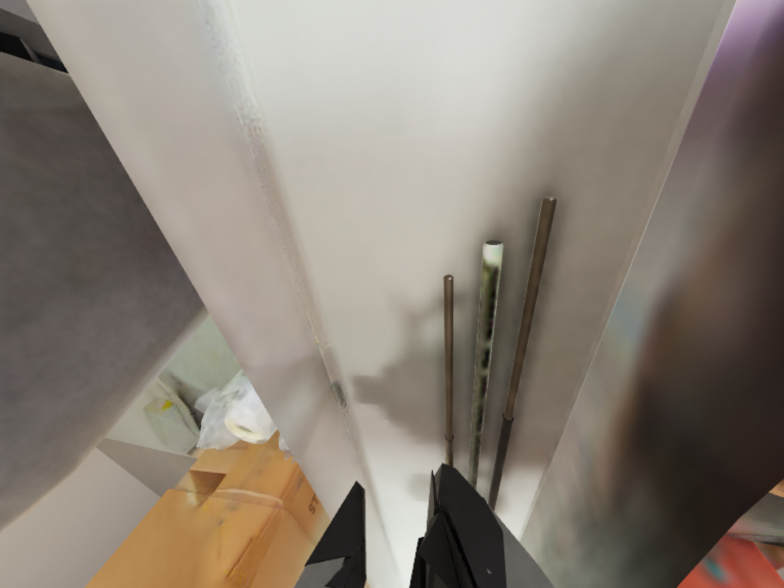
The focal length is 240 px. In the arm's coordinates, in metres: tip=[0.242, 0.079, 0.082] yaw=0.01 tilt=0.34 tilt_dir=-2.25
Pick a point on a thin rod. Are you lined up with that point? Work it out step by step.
Thin rod: at (448, 383)
Going straight down, the gripper lands at: (410, 384)
Error right in the picture ≈ 0.020 m
Error up in the picture ≈ 0.013 m
Picture right, in the arm's axes = (cos(yaw), sin(yaw)) = (cos(0.01), sin(0.01)) = (1.000, 0.010)
Picture up, in the arm's axes = (-sin(yaw), cos(yaw)) = (-0.010, 1.000)
Move = error right × picture right + error up × picture up = 0.020 × (1.000, 0.010) + 0.013 × (-0.010, 1.000) = (0.020, 0.013) m
New position = tip + move = (0.242, 0.079) + (0.020, 0.013) = (0.262, 0.092) m
Distance to move = √(0.020² + 0.013²) = 0.024 m
Lined up (within 0.02 m)? 0.024 ≥ 0.02, so no
